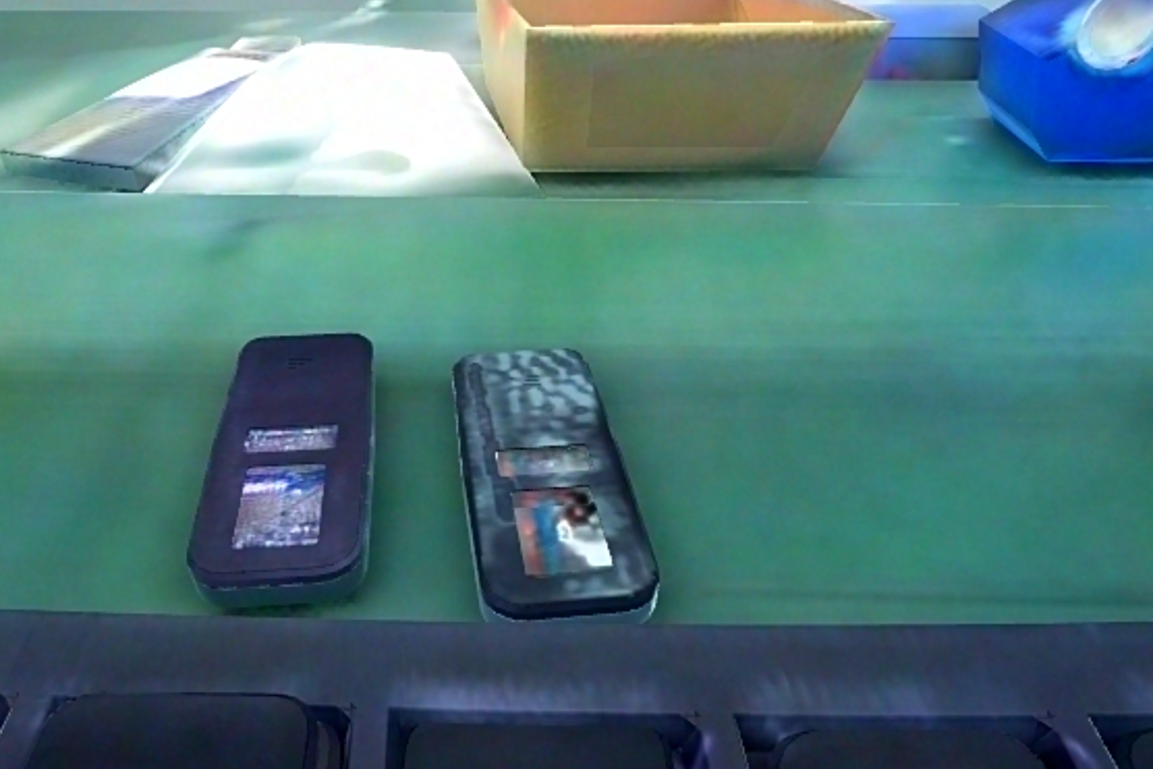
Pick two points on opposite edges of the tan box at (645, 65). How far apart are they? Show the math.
Physical size ≈ 23.7 cm
Opposite edges: (483, 69), (874, 61)
Size in the image = √((874 - 483)² + (69 - 61)²) = 391 px
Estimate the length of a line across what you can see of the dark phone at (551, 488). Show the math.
Physical size ≈ 4.8 cm
Opposite edges: (464, 502), (630, 477)
Size in the image = √((630 - 464)² + (502 - 477)²) = 168 px
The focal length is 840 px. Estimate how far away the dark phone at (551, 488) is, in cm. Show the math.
Distance = focal length × physical size / size in the image = 840 × 4.8 / 168 = 24.0 cm
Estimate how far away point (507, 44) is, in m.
0.49
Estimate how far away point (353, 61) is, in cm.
57.8
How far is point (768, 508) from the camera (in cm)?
25.5
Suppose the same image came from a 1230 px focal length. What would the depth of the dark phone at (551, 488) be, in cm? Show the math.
Distance = focal length × physical size / size in the image = 1230 × 4.8 / 168 = 35.1 cm
